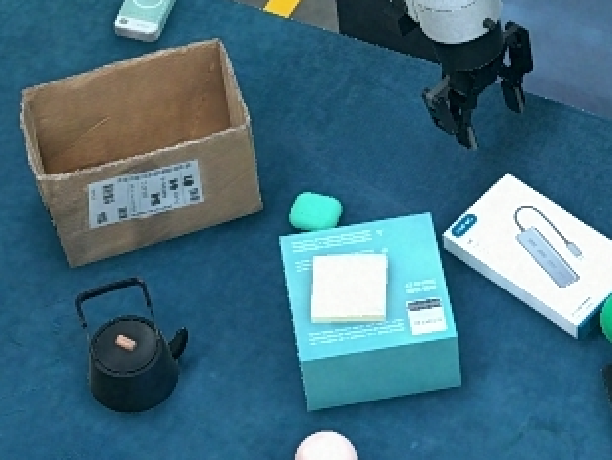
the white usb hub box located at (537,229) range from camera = 2.49 m.
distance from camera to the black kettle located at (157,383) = 2.40 m.
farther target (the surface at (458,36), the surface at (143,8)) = The surface at (143,8).
